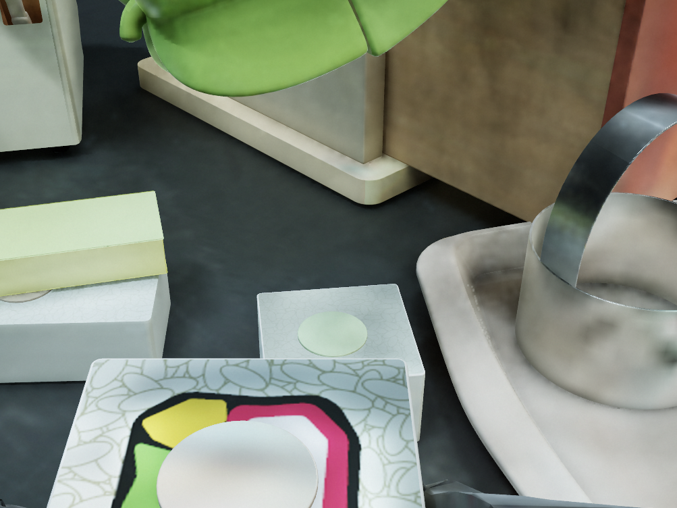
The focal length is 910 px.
Input: the spot at pixel 221,393 or the spot at pixel 111,213 nearer to camera
Output: The spot at pixel 221,393.
Input: Is it the case that the spot at pixel 571,396 lies farther from the camera than the spot at pixel 660,157? (yes/no)
Output: No.
Input: Need depth of the metal ring at 623,352 from the camera.
Output: 225mm.
Input: Could you estimate how much farther the spot at pixel 208,91 is from the camera than the spot at pixel 138,438?
Output: 52mm.
Input: So how far is the spot at pixel 111,213 from the metal ring at 623,352?
Output: 141mm.
Input: Estimate, in the real 3D scene, the distance from the spot at pixel 208,91 to the spot at pixel 221,393.
Output: 63mm.
Input: Estimate depth: the spot at pixel 192,473.
Output: 90mm.
Input: What distance is there between the spot at pixel 660,157 and the spot at pixel 138,438?
Output: 225mm.
